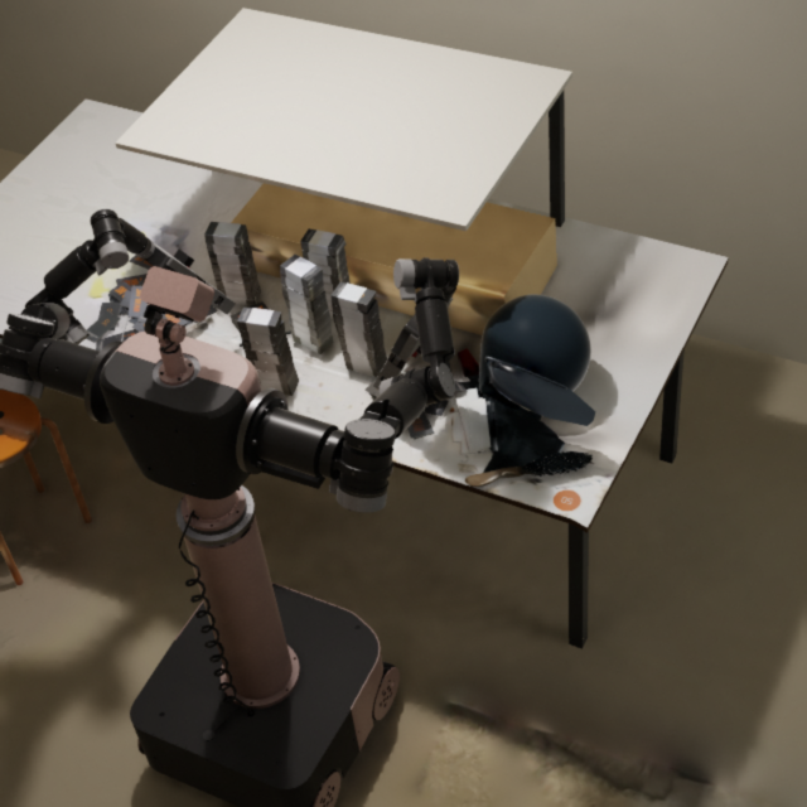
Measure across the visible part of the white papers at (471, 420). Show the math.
Actual size ≈ 8.4 cm
Edges: (451, 423), (487, 419)
Size in pixels = √((487 - 451)² + (423 - 419)²) = 36 px
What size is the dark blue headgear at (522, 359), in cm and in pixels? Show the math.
Actual size ≈ 24.3 cm
Edges: (480, 359), (589, 359)
Size in pixels = 589 - 480 = 109 px
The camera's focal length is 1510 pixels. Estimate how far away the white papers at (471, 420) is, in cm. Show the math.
Depth = focal length × actual size / size in pixels = 1510 × 8.4 / 36 = 352.3 cm
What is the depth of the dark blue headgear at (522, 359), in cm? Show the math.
Depth = focal length × actual size / size in pixels = 1510 × 24.3 / 109 = 336.6 cm
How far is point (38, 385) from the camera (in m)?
3.04
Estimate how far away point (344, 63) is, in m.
3.65
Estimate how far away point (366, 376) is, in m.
3.56
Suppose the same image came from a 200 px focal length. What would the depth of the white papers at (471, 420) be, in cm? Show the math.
Depth = focal length × actual size / size in pixels = 200 × 8.4 / 36 = 46.7 cm
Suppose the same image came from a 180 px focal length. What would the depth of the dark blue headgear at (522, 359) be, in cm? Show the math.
Depth = focal length × actual size / size in pixels = 180 × 24.3 / 109 = 40.1 cm
